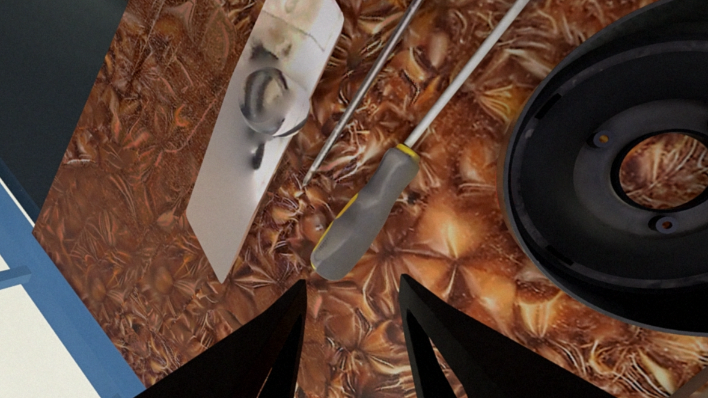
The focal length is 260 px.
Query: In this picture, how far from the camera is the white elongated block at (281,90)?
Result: 14.1cm.
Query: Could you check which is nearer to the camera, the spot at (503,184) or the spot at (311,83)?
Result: The spot at (503,184).
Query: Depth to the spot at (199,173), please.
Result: 19.4cm.
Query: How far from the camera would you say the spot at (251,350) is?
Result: 5.9cm.
